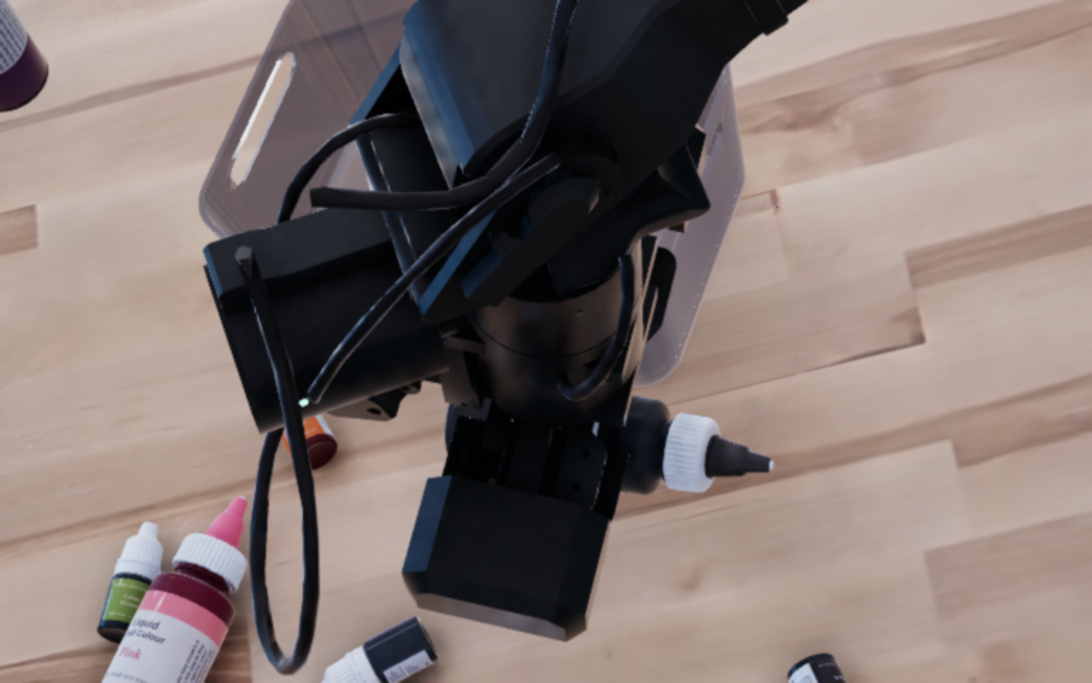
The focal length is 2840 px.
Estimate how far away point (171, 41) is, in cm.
128.4
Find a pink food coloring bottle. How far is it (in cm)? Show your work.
Location: (181, 601)
Opposite edges: (135, 616), (215, 656)
Apparent span = √((215 − 135)² + (656 − 616)²) = 89 px
Physical span ≈ 3.5 cm
Distance from the camera = focal length × physical span / apparent span = 2840 × 3.5 / 89 = 111.7 cm
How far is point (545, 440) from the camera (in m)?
0.934
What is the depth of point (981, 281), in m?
1.117
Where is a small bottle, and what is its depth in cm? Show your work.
Location: (411, 650)
Opposite edges: (371, 667), (429, 636)
Apparent span = √((429 − 371)² + (667 − 636)²) = 66 px
Physical span ≈ 2.5 cm
Distance from the camera = focal length × physical span / apparent span = 2840 × 2.5 / 66 = 107.6 cm
